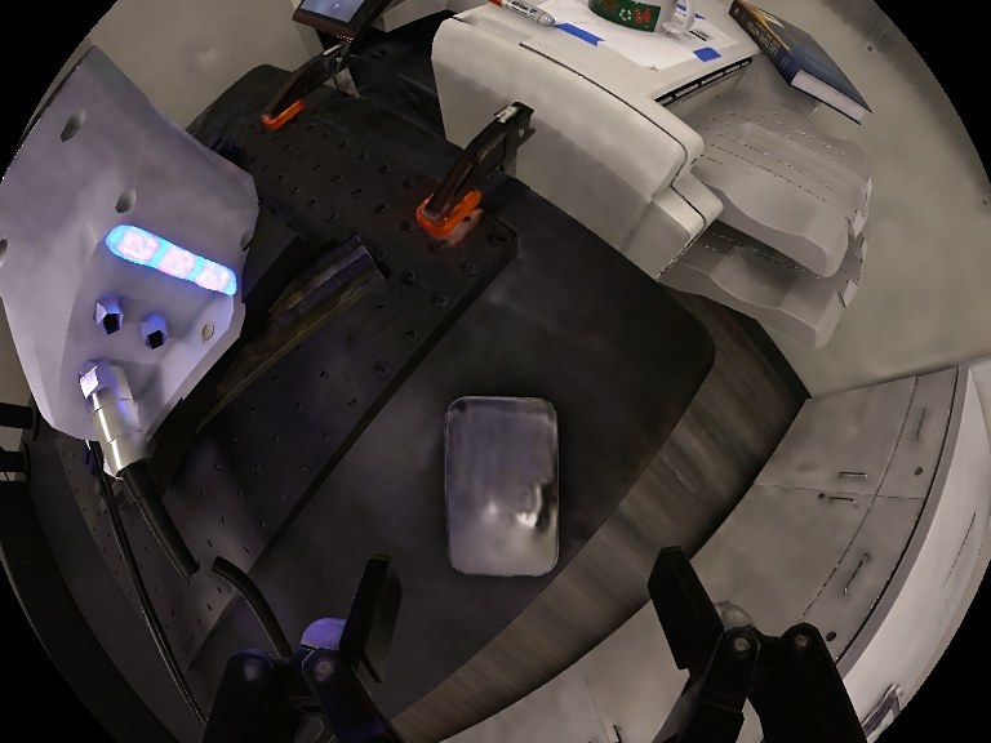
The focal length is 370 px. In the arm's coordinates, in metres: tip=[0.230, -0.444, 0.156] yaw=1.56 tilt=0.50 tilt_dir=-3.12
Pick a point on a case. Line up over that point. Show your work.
Case: pixel (515, 483)
Where the gripper would land: (518, 512)
Offset right in the picture ~ -0.002 m
Offset up in the picture ~ 0.016 m
Picture right, in the arm's axes = (cos(yaw), sin(yaw)) = (cos(1.56), sin(1.56)) = (0.011, 1.000)
Picture up, in the arm's axes = (-sin(yaw), cos(yaw)) = (-1.000, 0.011)
Move = offset right * picture right + offset up * picture up = -0.002 * (0.011, 1.000) + 0.016 * (-1.000, 0.011) = (-0.016, -0.002) m
Goal = tip + move = (0.230, -0.444) + (-0.016, -0.002) = (0.214, -0.446) m
Distance to move = sqrt((-0.016)**2 + (-0.002)**2) = 0.016 m
Lined up already (within 0.02 m)? 0.016 < 0.02, so yes
